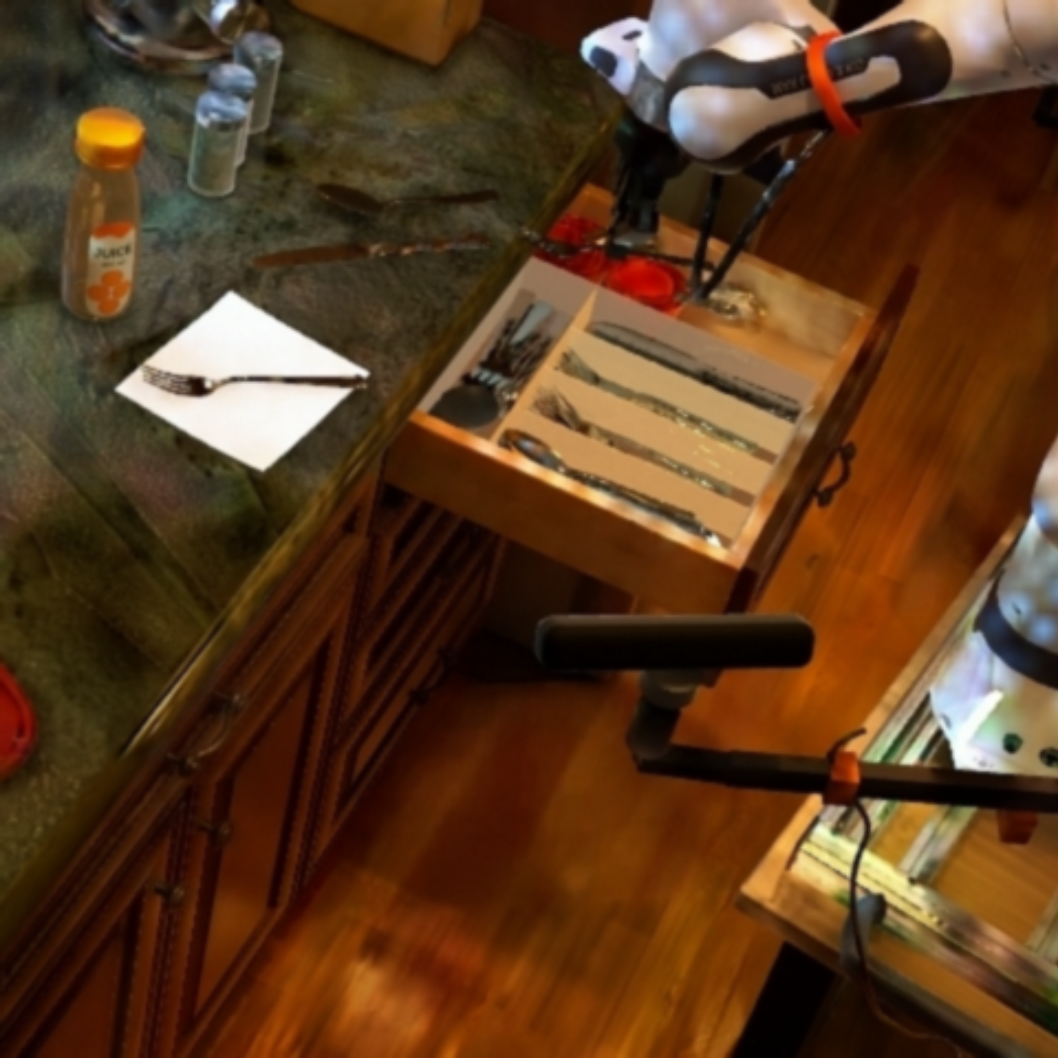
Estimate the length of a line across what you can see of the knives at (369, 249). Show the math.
Physical size ≈ 22.3 cm
Edge pixels: (253, 260), (489, 239)
Apparent size = √((489 − 253)² + (260 − 239)²) = 237 px
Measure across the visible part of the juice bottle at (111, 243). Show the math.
Physical size ≈ 6.0 cm
Edge pixels: (64, 238), (138, 247)
Apparent size = √((138 − 64)² + (247 − 238)²) = 75 px
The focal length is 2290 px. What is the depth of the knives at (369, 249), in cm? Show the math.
Depth = focal length × physical size ÷ apparent size = 2290 × 22.3 ÷ 237 = 215.5 cm
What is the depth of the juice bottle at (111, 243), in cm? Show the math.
Depth = focal length × physical size ÷ apparent size = 2290 × 6.0 ÷ 75 = 183.2 cm
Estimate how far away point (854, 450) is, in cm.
225.9
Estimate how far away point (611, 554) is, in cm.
210.0
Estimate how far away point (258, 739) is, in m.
2.052
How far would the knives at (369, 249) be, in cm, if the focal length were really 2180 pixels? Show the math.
Depth = focal length × physical size ÷ apparent size = 2180 × 22.3 ÷ 237 = 205.1 cm
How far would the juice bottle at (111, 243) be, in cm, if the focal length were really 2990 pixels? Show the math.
Depth = focal length × physical size ÷ apparent size = 2990 × 6.0 ÷ 75 = 239.2 cm
